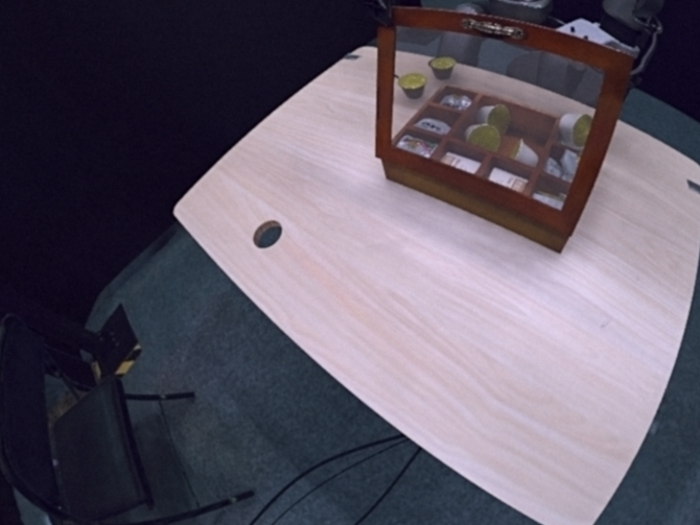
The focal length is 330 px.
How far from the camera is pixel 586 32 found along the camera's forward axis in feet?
0.688

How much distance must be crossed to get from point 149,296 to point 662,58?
2.897 metres

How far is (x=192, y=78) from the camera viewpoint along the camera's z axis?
1081 mm

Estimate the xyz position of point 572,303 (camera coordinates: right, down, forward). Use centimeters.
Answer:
(24.6, 4.8, 30.5)

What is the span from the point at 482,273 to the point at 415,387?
0.486 feet

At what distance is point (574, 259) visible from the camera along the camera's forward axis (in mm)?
325

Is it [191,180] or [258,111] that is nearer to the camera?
[191,180]

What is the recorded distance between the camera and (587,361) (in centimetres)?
27.1

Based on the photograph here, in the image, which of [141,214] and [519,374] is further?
[141,214]

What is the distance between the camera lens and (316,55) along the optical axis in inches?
58.95

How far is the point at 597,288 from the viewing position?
0.301 metres

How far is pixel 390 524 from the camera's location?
71.0 centimetres

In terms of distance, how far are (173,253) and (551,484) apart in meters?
1.622

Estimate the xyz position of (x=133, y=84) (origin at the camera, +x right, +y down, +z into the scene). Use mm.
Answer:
(-817, -648, 905)

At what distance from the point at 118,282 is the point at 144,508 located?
114.4 cm

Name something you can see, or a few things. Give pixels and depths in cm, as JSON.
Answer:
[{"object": "black chair", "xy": [91, 496], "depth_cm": 51.8}, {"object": "brown wooden compartment box", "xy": [534, 154], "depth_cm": 27.2}]

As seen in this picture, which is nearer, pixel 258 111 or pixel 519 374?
pixel 519 374

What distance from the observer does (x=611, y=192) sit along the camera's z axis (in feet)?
1.134
